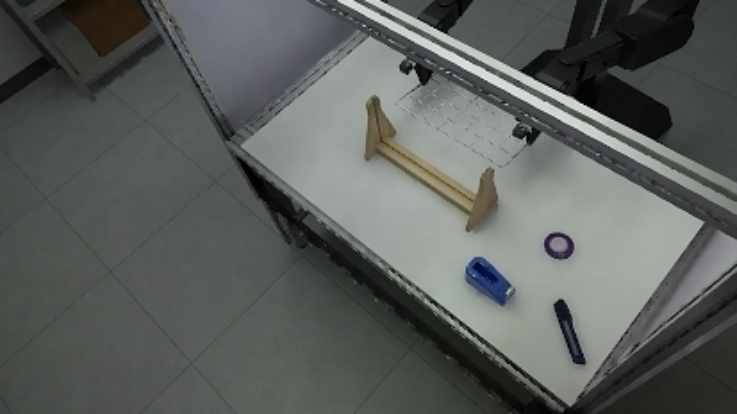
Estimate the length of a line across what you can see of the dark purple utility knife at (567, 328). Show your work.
Actual size ≈ 14.3 cm
Edges: (558, 300), (580, 364)
Size in the image = √((580 - 558)² + (364 - 300)²) = 68 px
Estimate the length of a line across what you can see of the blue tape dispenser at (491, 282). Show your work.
Actual size ≈ 12.0 cm
Edges: (468, 264), (510, 298)
Size in the image = √((510 - 468)² + (298 - 264)²) = 54 px
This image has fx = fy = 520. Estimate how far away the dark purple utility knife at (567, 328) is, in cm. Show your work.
Distance = focal length · actual size / size in the image = 520 · 14.3 / 68 = 109.4 cm
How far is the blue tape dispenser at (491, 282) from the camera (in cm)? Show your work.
Distance = focal length · actual size / size in the image = 520 · 12.0 / 54 = 115.6 cm
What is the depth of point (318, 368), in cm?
193.9
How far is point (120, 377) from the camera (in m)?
2.014
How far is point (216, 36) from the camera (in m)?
1.372
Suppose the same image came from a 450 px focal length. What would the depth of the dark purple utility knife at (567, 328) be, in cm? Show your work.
Distance = focal length · actual size / size in the image = 450 · 14.3 / 68 = 94.6 cm
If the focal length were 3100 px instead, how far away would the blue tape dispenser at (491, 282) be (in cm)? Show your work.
Distance = focal length · actual size / size in the image = 3100 · 12.0 / 54 = 688.9 cm
